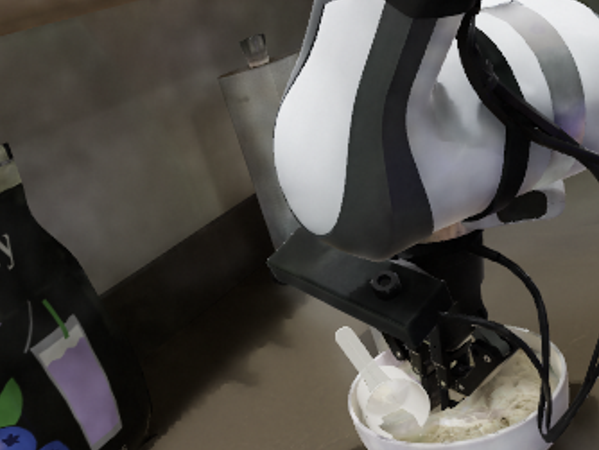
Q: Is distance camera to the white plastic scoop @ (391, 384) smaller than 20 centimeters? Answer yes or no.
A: no
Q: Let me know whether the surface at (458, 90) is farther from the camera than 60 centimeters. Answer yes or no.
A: no
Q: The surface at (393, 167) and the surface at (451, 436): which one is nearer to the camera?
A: surface at (393, 167)
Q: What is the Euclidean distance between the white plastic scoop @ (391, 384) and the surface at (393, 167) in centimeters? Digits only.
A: 29.6
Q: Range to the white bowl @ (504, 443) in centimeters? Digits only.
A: 45.3
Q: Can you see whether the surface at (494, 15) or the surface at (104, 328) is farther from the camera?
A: surface at (104, 328)
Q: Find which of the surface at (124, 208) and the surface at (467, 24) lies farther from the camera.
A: surface at (124, 208)
